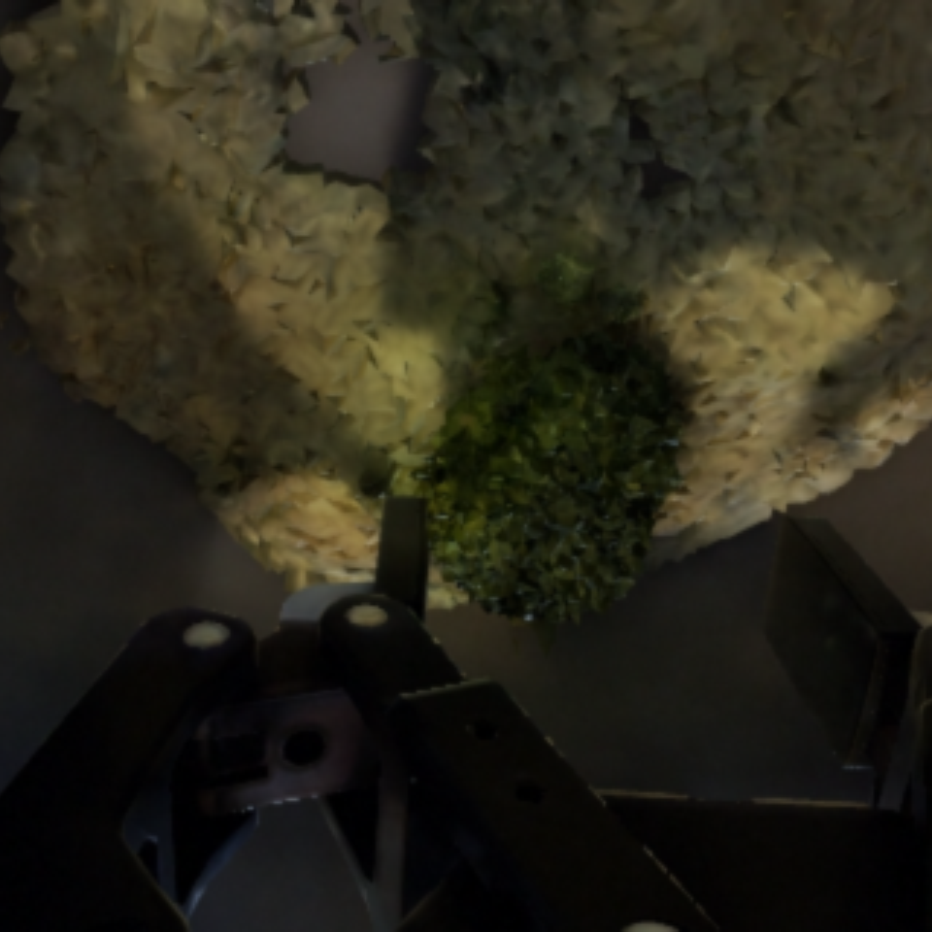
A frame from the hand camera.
sideways move to the spot at pixel 758,703: Right by 3 cm.
Gripper-view vertical move to the spot at pixel 423,42: Up.
the spot at pixel 423,42 horizontal side vs hand: Left.
Image-frame vertical shift to point the fingers at the spot at pixel 758,703: Down.
